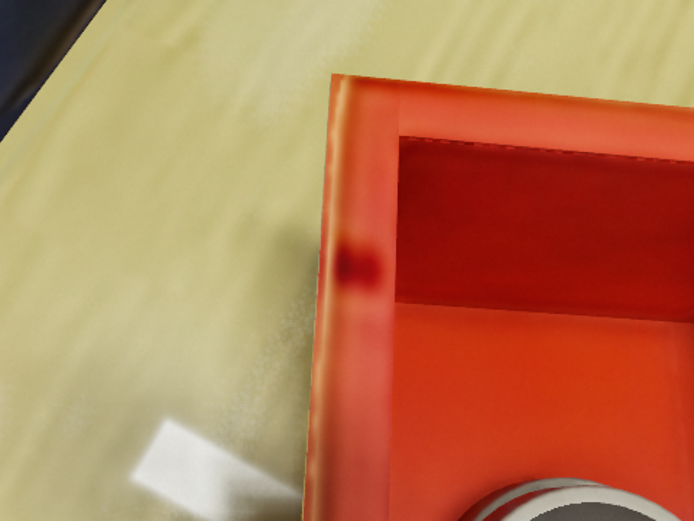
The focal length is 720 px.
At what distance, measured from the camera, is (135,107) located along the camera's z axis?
192mm

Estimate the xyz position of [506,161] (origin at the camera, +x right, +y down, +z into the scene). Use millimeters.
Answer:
(24, -15, 107)

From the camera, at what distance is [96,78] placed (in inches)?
7.65

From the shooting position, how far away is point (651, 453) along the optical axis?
0.534 ft

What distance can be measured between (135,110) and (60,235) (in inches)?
1.53

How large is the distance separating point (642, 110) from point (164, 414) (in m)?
0.120

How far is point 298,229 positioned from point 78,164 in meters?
0.059

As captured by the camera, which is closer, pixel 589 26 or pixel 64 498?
pixel 64 498

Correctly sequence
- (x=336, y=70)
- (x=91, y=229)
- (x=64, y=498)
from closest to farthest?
(x=64, y=498) < (x=91, y=229) < (x=336, y=70)

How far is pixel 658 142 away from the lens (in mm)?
106

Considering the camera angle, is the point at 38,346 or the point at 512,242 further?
the point at 38,346

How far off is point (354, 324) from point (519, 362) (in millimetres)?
86

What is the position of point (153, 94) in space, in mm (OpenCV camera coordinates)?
(-52, -44, 194)

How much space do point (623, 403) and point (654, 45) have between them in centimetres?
11.1

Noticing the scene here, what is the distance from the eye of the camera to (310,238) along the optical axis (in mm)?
184

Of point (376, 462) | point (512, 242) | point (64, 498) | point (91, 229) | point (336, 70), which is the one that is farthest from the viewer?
point (336, 70)

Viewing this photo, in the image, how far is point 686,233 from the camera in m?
0.128

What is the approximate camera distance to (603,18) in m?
0.215

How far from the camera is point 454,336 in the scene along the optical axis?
0.551ft

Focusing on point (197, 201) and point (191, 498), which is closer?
point (191, 498)

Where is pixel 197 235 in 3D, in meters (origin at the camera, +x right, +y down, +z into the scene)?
(-0.038, -0.006, 0.182)

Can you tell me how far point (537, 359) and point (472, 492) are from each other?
0.113ft

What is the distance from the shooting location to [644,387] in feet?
0.551
